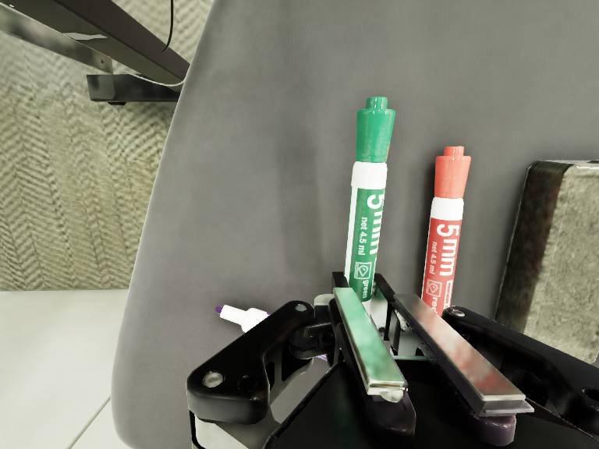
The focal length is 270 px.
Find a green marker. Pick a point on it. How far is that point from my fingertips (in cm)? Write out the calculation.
Where the fingertips would meet: at (355, 288), depth: about 16.9 cm
Green marker: at (361, 237), depth: about 14.4 cm
Forward = object depth - fingertip depth = 14.4 - 16.9 = -2.5 cm
Right of the fingertips: about -0.2 cm
Down from the fingertips: about -3.2 cm
Straight-line distance = sqrt(forward^2 + right^2 + down^2) = sqrt((-2.5)^2 + (-0.2)^2 + (-3.2)^2) = 4.1 cm
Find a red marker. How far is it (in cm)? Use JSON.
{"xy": [442, 212], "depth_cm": 16.4}
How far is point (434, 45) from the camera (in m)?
0.16
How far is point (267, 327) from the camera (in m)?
0.10
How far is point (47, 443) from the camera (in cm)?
47.8
